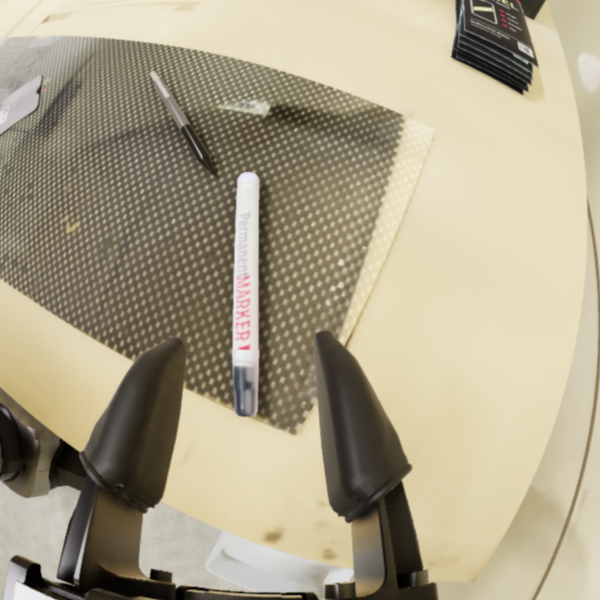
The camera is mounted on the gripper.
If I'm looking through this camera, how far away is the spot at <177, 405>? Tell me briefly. The spot at <177, 405> is at a depth of 3.4 inches.
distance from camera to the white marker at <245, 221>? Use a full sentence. The white marker at <245, 221> appears at a camera distance of 7.9 inches.
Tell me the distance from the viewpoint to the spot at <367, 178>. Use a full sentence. Relative to the camera, the spot at <367, 178> sits at a depth of 8.7 inches.
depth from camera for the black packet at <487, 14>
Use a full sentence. Looking through the camera, the black packet at <487, 14> is about 8.6 inches away.
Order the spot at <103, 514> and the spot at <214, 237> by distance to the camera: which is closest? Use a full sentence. Between the spot at <214, 237> and the spot at <103, 514>, the nearer to the camera turns out to be the spot at <103, 514>.
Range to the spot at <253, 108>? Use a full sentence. From the viewpoint of this photo, the spot at <253, 108> is 9.1 inches away.
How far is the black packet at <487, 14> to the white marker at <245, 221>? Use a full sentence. Between the black packet at <487, 14> and the white marker at <245, 221>, the distance is 13.8 inches.
